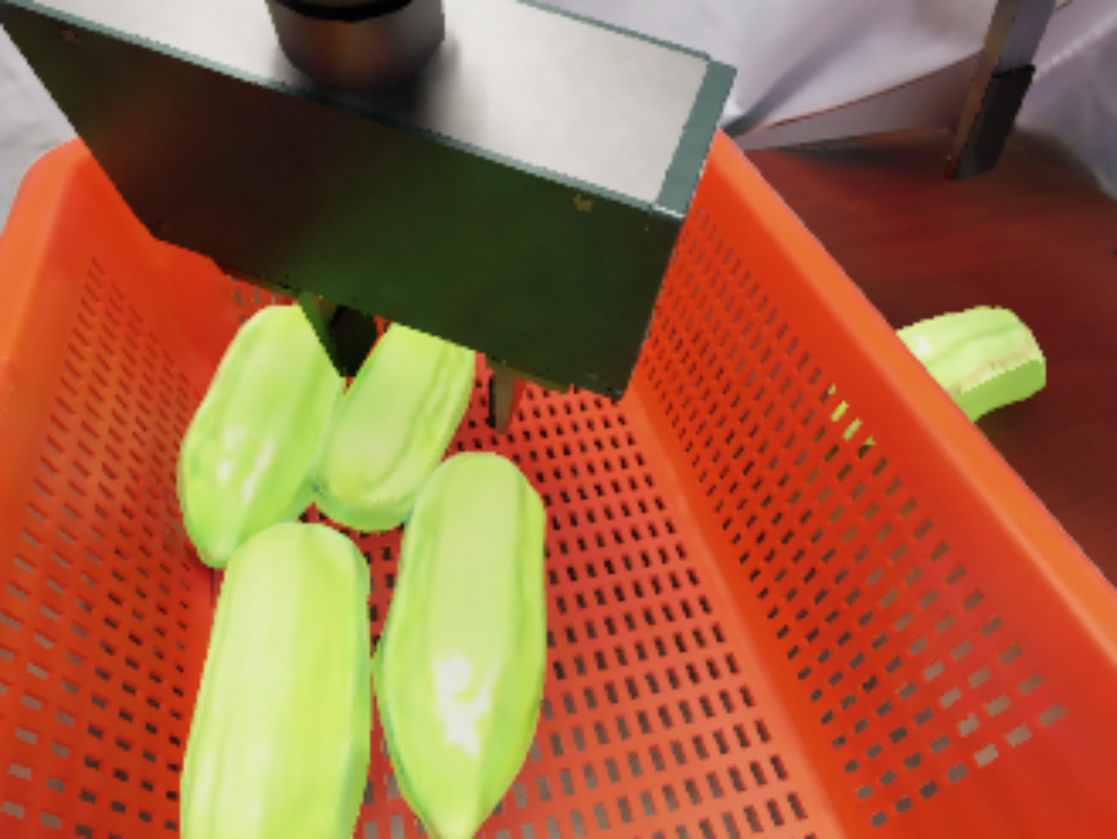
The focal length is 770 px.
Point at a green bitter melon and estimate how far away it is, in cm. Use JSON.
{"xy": [456, 765], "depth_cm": 19.9}
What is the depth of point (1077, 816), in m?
0.17
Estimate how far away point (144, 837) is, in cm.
19.4
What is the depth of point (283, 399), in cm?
27.7
